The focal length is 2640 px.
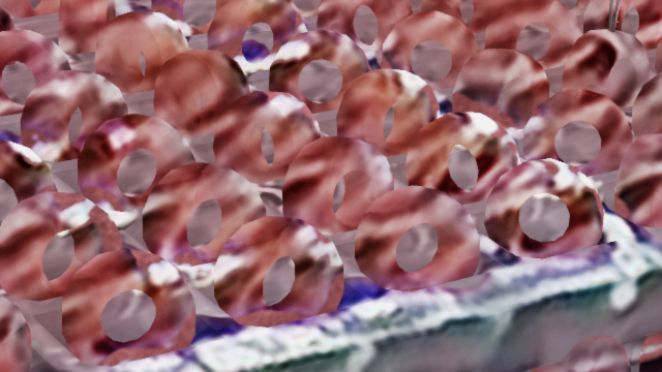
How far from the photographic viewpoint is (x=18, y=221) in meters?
0.526

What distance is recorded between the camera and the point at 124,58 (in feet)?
2.180

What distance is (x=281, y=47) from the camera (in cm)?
65.4

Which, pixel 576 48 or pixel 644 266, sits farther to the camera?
pixel 576 48

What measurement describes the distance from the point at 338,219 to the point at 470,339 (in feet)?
0.221

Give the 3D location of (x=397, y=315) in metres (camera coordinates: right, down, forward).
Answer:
(0.013, 0.026, 0.523)

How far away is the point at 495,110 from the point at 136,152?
3.74 inches

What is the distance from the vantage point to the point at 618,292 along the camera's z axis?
0.551 m

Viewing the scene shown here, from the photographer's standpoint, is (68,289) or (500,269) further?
(500,269)

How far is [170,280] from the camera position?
0.502 metres

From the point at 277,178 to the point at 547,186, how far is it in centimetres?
6.6

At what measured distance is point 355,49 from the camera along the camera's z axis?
2.138 feet

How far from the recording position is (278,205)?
587 mm

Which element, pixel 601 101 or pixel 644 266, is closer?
pixel 644 266

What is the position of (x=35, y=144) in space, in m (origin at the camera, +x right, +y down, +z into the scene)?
(-0.067, -0.010, 0.602)

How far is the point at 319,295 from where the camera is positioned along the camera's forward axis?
529mm

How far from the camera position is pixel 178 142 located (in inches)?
22.87

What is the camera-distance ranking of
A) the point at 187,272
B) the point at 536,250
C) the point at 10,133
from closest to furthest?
the point at 187,272, the point at 536,250, the point at 10,133

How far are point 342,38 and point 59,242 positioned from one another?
127 mm

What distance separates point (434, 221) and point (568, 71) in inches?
5.21

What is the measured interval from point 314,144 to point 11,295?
83 mm

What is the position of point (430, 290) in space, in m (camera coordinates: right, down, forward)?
(0.020, 0.021, 0.537)

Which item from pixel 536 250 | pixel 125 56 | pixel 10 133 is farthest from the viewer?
pixel 125 56
